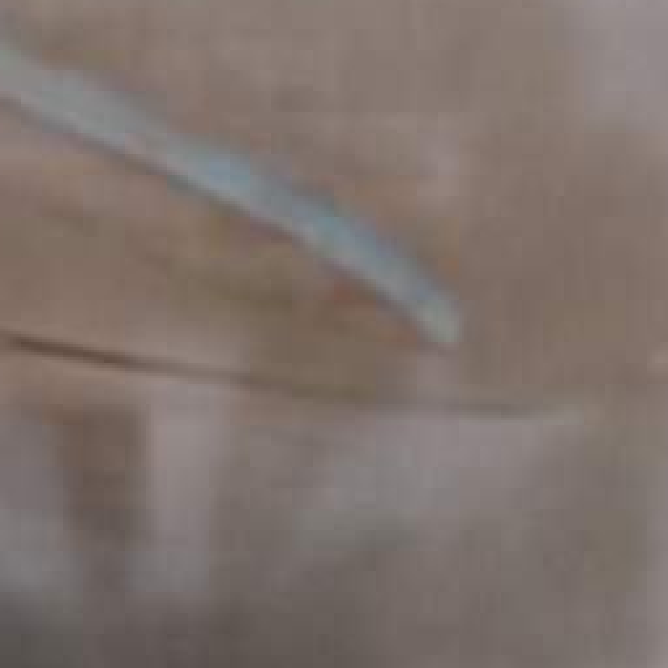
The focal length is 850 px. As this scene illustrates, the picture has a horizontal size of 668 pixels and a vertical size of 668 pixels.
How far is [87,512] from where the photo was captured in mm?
79

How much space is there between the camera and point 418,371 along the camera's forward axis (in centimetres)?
7.6

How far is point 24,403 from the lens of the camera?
74 mm

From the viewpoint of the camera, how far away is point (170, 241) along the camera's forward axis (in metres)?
0.070

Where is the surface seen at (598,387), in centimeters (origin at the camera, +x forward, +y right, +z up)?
(7.8, 2.5, -0.5)

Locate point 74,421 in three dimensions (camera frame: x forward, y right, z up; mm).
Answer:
(76, -24, -8)

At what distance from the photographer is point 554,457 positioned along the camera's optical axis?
3.19 inches

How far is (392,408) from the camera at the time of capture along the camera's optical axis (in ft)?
0.254

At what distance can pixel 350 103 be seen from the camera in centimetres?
6.6

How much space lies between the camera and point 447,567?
0.279 feet

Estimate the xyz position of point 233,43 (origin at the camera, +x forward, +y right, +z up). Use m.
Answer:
(0.064, -0.008, 0.023)

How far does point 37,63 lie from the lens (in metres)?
0.063

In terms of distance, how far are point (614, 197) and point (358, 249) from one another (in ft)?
0.076
